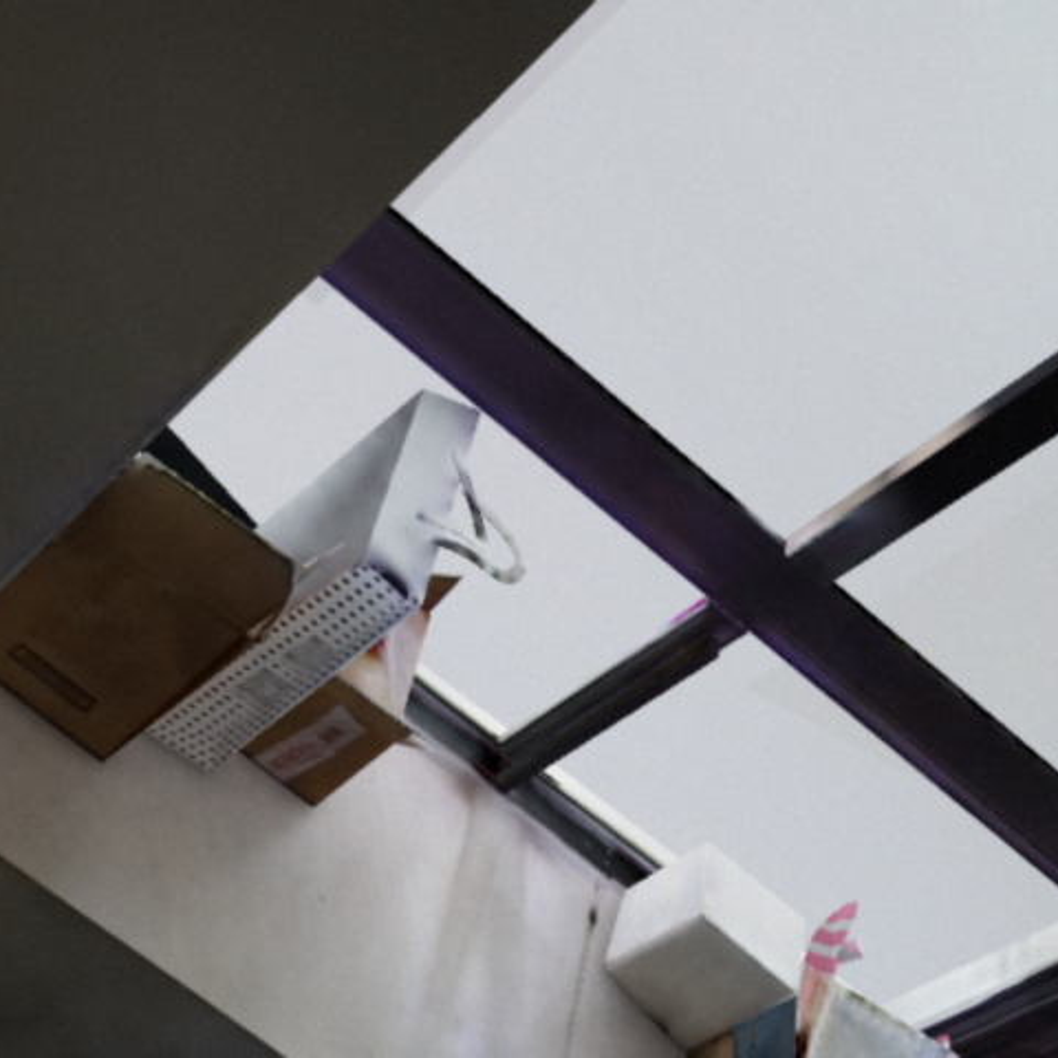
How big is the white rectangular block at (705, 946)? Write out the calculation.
Actual size ≈ 22.5 cm
Edges: (640, 882), (768, 1009)
Size in the image = √((768 - 640)² + (1009 - 882)²) = 180 px
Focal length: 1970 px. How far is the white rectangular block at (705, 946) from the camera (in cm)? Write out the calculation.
Depth = focal length · actual size / size in the image = 1970 · 22.5 / 180 = 246.2 cm
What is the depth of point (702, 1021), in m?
2.463
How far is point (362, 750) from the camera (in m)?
2.245
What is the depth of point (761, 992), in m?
2.419
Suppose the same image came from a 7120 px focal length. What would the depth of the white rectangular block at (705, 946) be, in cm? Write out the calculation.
Depth = focal length · actual size / size in the image = 7120 · 22.5 / 180 = 890.0 cm
